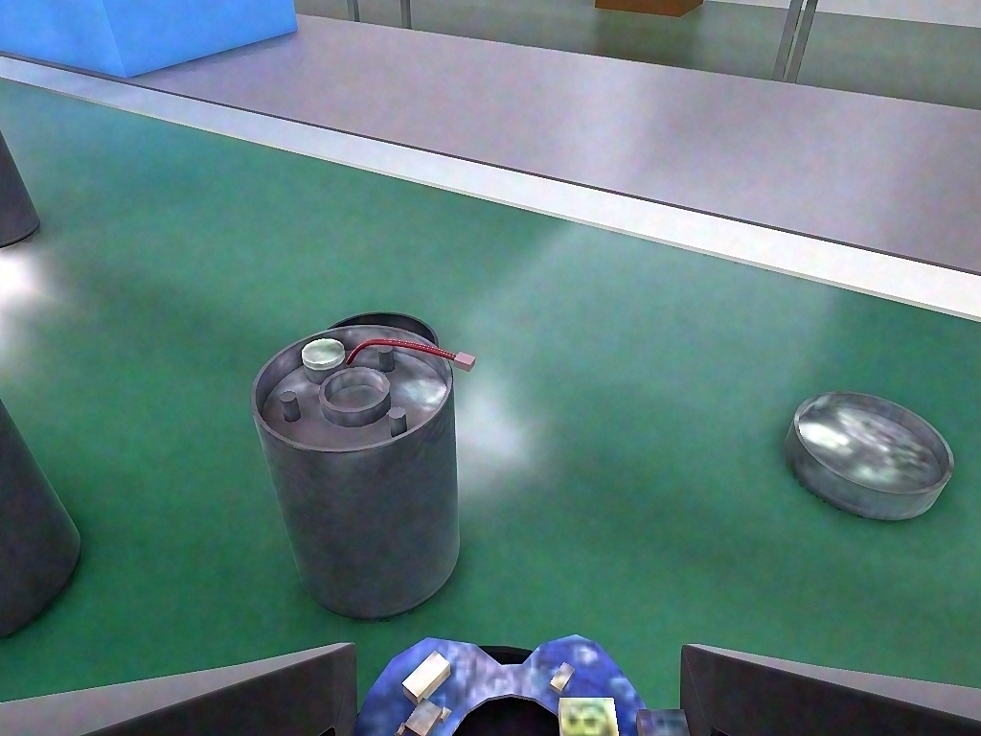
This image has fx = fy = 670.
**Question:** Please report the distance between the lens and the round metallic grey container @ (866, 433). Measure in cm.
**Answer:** 29 cm.

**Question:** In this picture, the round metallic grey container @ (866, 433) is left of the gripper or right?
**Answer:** Right.

